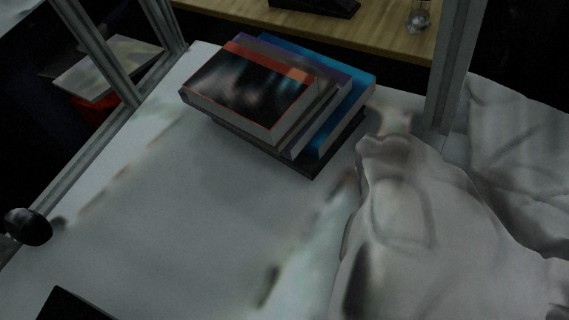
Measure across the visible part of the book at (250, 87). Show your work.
Physical span ≈ 13.1 cm
Edges: (231, 124), (267, 57)
Apparent span = √((267 - 231)² + (124 - 57)²) = 76 px
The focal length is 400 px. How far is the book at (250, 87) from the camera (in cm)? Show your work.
Depth = focal length × physical span / apparent span = 400 × 13.1 / 76 = 68.9 cm
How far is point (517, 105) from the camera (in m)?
0.665
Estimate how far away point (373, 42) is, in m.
0.824
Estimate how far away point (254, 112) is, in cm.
60.7
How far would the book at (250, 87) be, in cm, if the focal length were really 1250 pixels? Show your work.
Depth = focal length × physical span / apparent span = 1250 × 13.1 / 76 = 215.5 cm
